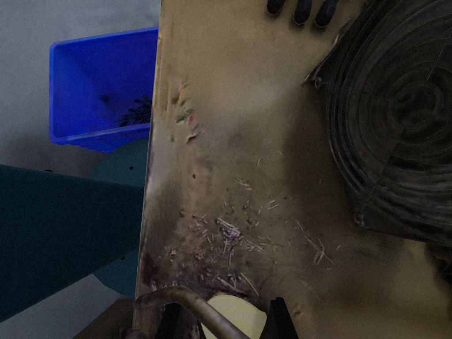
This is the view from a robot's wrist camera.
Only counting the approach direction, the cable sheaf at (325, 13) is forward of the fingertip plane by 9.5 centimeters.
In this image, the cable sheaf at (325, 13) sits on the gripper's right.
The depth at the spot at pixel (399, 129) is 8.3 centimeters.
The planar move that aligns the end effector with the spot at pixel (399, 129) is 8.4 centimeters right and 10.0 centimeters up.
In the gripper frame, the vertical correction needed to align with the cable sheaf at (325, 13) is 18.4 centimeters up.
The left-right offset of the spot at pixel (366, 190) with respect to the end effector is 8.3 centimeters right.
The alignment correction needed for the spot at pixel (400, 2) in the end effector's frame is 7.2 centimeters right and 15.2 centimeters up.
